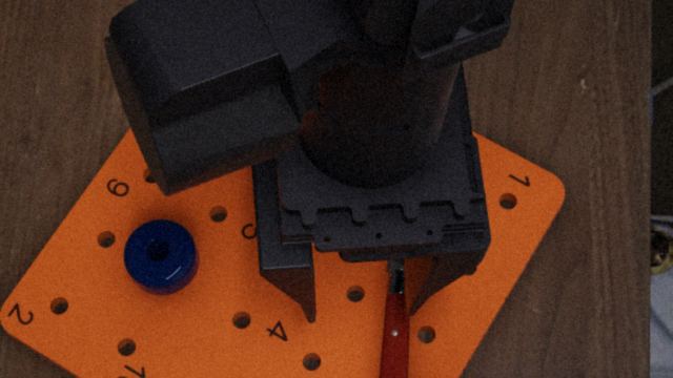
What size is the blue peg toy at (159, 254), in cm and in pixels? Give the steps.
True size ~ 3.5 cm
Opposite edges: (144, 223), (178, 291)
Size in the image = sqrt((178 - 144)**2 + (291 - 223)**2) = 76 px
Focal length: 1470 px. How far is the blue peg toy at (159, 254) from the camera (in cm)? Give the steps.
Depth = focal length * true size / size in the image = 1470 * 3.5 / 76 = 67.7 cm
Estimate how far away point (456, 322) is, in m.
0.701
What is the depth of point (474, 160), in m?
0.598
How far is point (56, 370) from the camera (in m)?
0.706
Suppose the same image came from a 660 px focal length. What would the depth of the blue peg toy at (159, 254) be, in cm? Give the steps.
Depth = focal length * true size / size in the image = 660 * 3.5 / 76 = 30.4 cm
